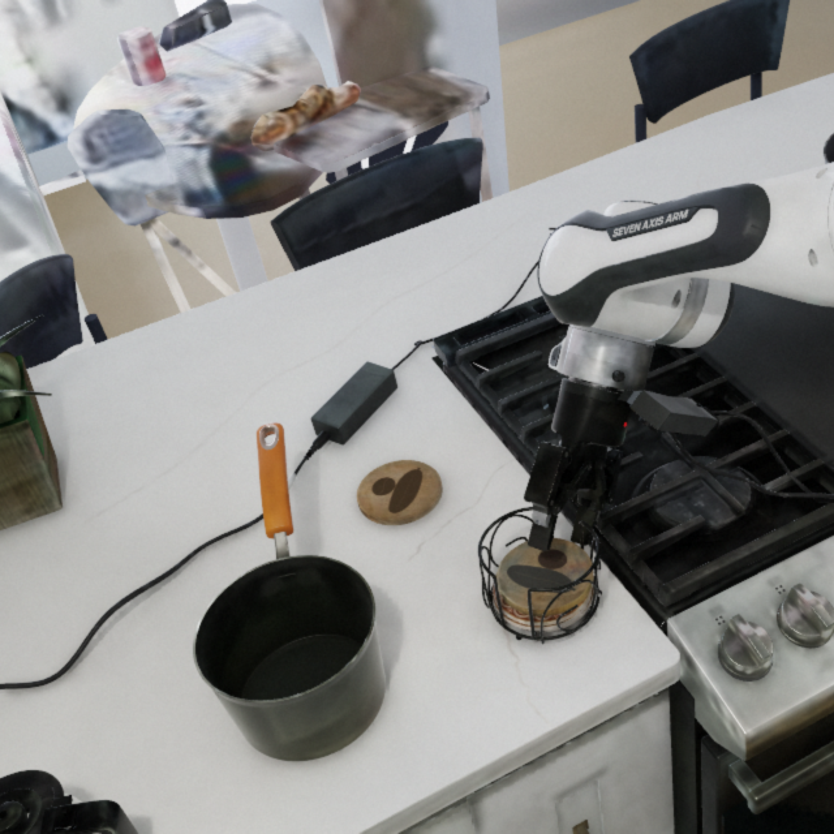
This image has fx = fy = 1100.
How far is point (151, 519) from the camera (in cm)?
131.2
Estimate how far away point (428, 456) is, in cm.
133.3
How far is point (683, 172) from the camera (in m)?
1.783
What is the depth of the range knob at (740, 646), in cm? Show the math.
Physical size ≈ 5.3 cm
Opposite edges: (721, 635), (771, 664)
Apparent size = sqrt((771 - 721)^2 + (664 - 635)^2) = 58 px
Depth = focal length * physical size / apparent size = 1100 * 5.3 / 58 = 100.5 cm
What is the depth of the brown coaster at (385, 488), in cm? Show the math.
Physical size ≈ 10.1 cm
Opposite edges: (357, 492), (441, 492)
Apparent size = 441 - 357 = 84 px
Depth = focal length * physical size / apparent size = 1100 * 10.1 / 84 = 132.3 cm
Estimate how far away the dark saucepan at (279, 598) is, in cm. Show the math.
Physical size ≈ 15.9 cm
Opposite edges: (193, 646), (345, 563)
Apparent size = sqrt((345 - 193)^2 + (646 - 563)^2) = 173 px
Depth = focal length * physical size / apparent size = 1100 * 15.9 / 173 = 101.1 cm
